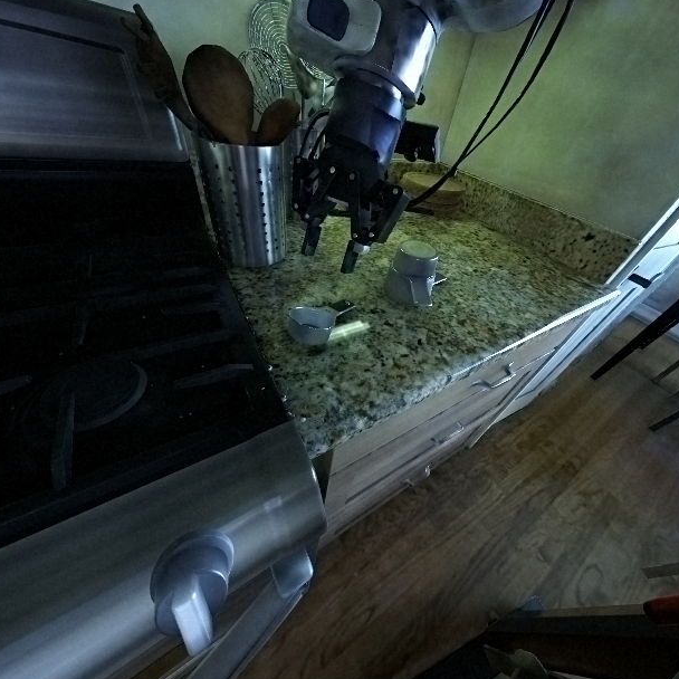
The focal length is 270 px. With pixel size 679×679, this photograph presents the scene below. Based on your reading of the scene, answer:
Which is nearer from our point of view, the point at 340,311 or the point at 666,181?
the point at 340,311

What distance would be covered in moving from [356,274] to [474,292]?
0.743ft

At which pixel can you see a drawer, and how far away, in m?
(423, 470), 0.974 m

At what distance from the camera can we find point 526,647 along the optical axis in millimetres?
627

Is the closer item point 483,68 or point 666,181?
point 666,181

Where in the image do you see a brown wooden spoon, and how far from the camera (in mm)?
[227,85], 363 mm

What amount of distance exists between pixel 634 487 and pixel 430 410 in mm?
1489

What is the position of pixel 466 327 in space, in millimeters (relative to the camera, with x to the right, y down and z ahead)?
(207, -24, 412)

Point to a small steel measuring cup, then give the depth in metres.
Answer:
(311, 332), 0.328 metres

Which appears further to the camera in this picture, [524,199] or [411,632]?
[411,632]

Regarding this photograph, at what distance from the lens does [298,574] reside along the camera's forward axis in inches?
10.06

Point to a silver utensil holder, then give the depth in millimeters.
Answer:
(257, 190), 390 millimeters

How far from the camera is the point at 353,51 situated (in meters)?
0.21

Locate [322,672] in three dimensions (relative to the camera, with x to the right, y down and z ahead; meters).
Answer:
(-0.033, 0.881, 0.783)

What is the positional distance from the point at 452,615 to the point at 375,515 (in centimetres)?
34.6

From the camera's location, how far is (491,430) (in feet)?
4.26

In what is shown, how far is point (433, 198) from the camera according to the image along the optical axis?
715 millimetres

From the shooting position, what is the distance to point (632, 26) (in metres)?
0.42

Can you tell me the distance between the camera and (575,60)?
0.50 meters

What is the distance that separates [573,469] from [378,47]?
5.472 ft

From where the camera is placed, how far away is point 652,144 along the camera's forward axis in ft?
1.45
